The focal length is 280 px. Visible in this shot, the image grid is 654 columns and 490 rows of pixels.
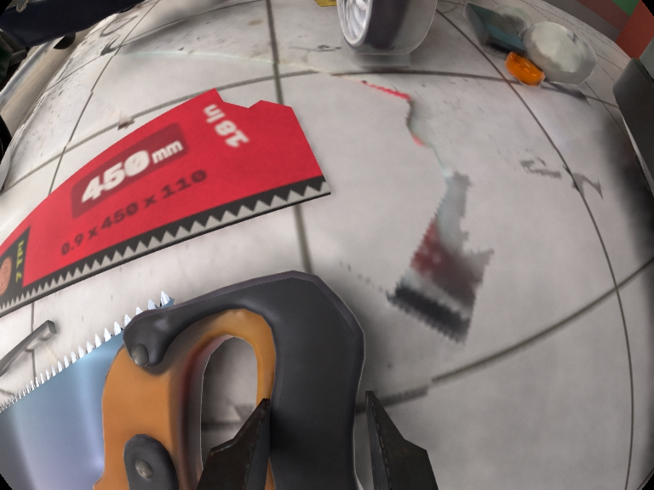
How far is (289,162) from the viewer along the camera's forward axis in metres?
0.137

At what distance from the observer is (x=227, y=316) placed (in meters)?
0.092

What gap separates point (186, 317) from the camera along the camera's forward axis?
0.288ft

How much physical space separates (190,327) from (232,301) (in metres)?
0.021

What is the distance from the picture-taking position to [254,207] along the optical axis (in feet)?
0.420

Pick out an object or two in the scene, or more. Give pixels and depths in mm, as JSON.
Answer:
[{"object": "thin rod", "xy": [34, 337], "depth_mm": 96}, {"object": "teal case", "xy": [484, 21], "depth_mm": 191}, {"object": "orange bottle cap", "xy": [535, 77], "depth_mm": 169}, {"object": "saw packaging card", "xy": [185, 157], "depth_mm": 140}]

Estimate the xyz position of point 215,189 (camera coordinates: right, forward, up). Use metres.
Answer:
(-0.058, 0.132, 0.029)

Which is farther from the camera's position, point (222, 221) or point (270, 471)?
point (222, 221)

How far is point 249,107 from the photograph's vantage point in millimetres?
153

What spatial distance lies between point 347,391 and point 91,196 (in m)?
0.188

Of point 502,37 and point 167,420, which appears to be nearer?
point 167,420

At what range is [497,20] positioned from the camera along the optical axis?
0.199 m

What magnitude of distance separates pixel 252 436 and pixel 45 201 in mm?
232

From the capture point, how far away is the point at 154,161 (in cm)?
14.0

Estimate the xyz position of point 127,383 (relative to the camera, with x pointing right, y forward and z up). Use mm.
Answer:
(-80, 80, -56)

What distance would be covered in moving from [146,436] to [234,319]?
0.210 feet

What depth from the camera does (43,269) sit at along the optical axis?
4.53 inches

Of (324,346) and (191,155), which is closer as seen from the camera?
(324,346)
